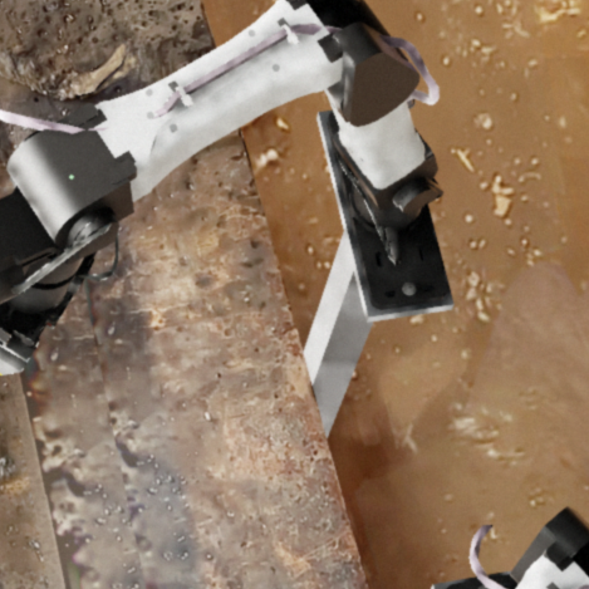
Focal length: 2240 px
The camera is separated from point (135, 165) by 1.55 metres.
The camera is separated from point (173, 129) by 1.56 metres.
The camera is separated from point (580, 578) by 1.42 metres.
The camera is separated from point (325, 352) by 2.29 metres.
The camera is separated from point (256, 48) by 1.57 metres.
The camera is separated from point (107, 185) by 1.54 metres.
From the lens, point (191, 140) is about 1.57 metres away.
